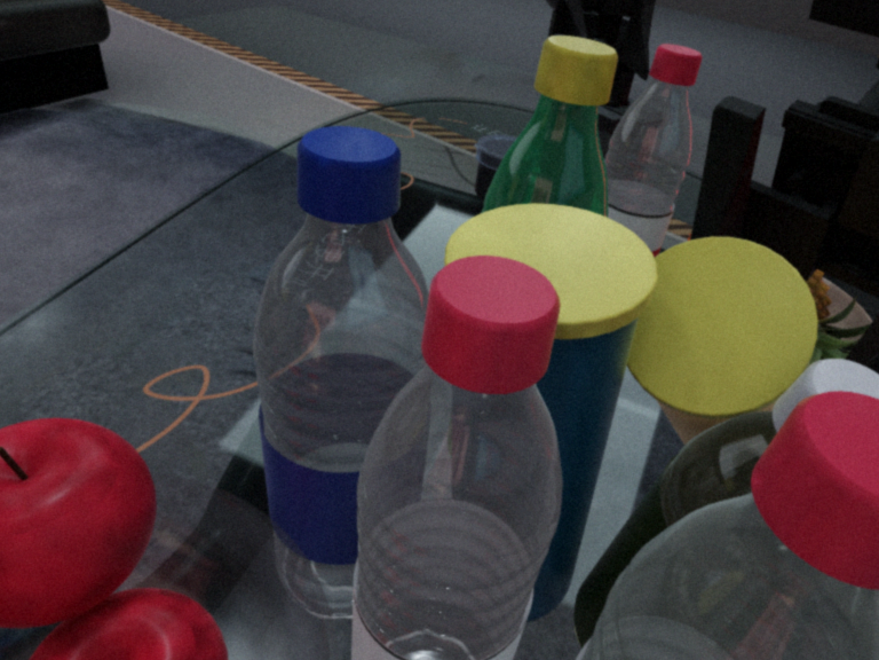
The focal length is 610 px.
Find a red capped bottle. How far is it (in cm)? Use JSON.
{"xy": [437, 647], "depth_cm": 18.5}
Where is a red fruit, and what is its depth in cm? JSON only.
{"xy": [26, 542], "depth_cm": 18.4}
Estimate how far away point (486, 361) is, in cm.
13.6
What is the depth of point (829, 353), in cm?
43.8
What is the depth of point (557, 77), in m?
0.244
